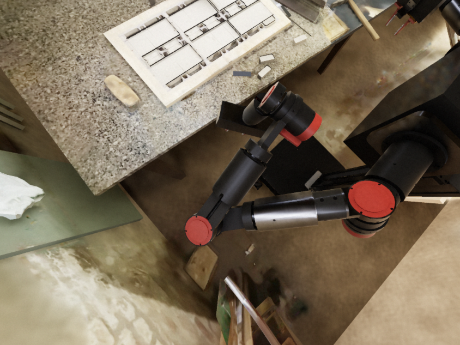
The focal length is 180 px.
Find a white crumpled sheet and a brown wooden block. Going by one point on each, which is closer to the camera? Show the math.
White crumpled sheet: at (7, 204), depth ~ 54.4 cm
Brown wooden block: at (201, 267), depth ~ 139.4 cm
Comparison: 54.4 < 139.4
Closer: white crumpled sheet
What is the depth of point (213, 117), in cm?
74.1
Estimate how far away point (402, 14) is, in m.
0.648
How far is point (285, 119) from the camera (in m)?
0.284
